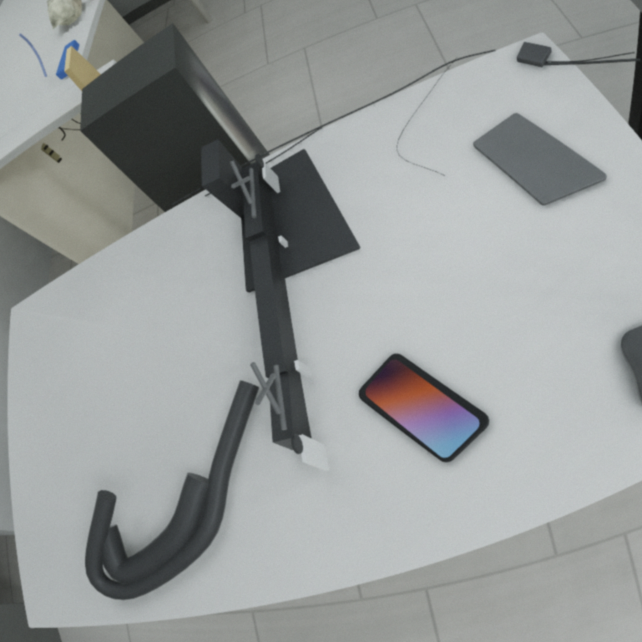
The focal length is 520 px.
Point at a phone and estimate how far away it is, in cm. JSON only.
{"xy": [408, 400], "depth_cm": 59.9}
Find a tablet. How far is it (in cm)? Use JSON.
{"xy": [524, 145], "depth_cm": 68.7}
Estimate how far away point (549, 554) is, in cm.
106.9
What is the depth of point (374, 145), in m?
0.78
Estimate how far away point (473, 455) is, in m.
0.56
